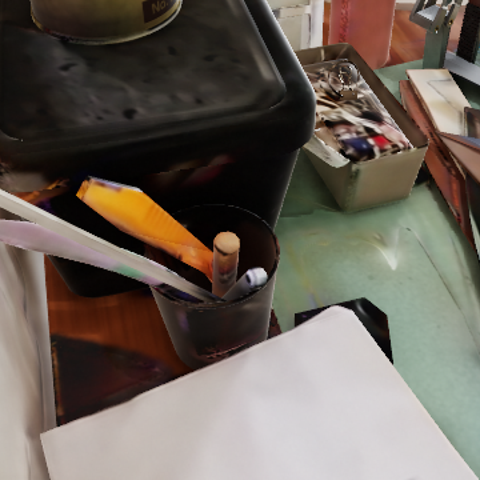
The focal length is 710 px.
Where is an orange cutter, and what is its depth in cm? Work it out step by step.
Location: (108, 200)
Endpoints: (141, 240), (162, 209)
Size in pixels = √((162 − 141)² + (240 − 209)²) = 37 px
True size ≈ 2.3 cm
Depth = focal length × true size ÷ size in pixels = 710 × 2.3 ÷ 37 = 44.1 cm
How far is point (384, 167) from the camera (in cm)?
56.7
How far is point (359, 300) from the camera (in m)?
0.490
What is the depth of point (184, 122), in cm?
43.4
